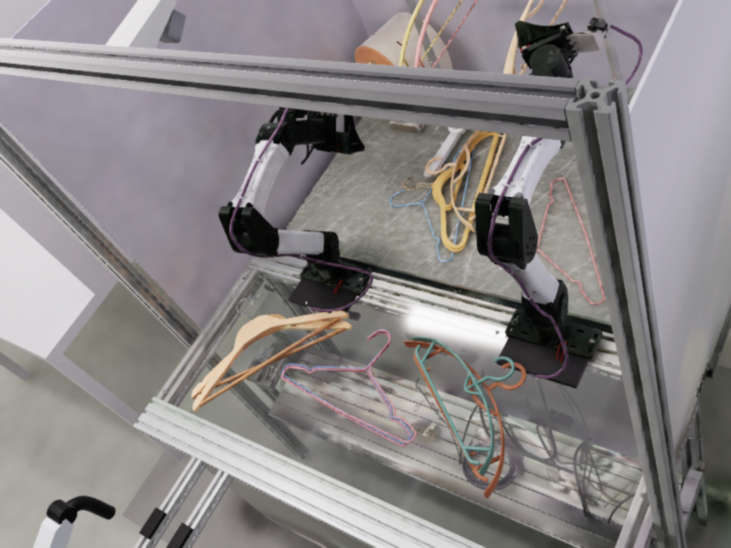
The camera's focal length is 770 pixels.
The depth offset of the mustard yellow hanger near (445, 173) relative to the orange hanger near (491, 487) is 0.57 m.
For the wooden hangers near (248, 332) versus the point at (252, 516), closer to the camera is the wooden hangers near (248, 332).
Taking depth into account, the wooden hangers near (248, 332) and the mustard yellow hanger near (445, 173) are 0.67 m apart.
Measured from the camera, the point at (560, 257) is 1.79 m away.
In this photo, of the point at (487, 250) and the point at (74, 52), the one closer to the camera is the point at (74, 52).
Looking through the camera, the point at (348, 199) is about 2.18 m away.
Of the point at (611, 61) and the point at (713, 542), the more distant from the viewpoint is the point at (713, 542).
